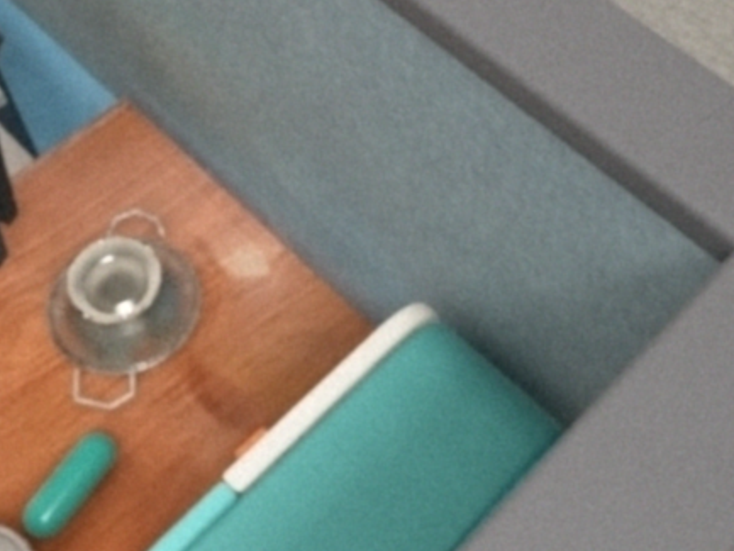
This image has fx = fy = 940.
[INFO] pixel [645, 209] depth estimate: 0.360 m
[INFO] true distance the teal capsule-shaped toy at pixel [50, 499] to pixel [117, 294]: 0.138 m
[INFO] Euclidean pixel [289, 375]–pixel [304, 155]: 0.160 m
[INFO] distance pixel [636, 141] to pixel [56, 246]: 0.461 m
[INFO] estimated 3D distance, pixel [367, 446] to pixel [645, 209]: 0.185 m
[INFO] estimated depth of the teal capsule-shaped toy at pixel [50, 499]: 0.567 m
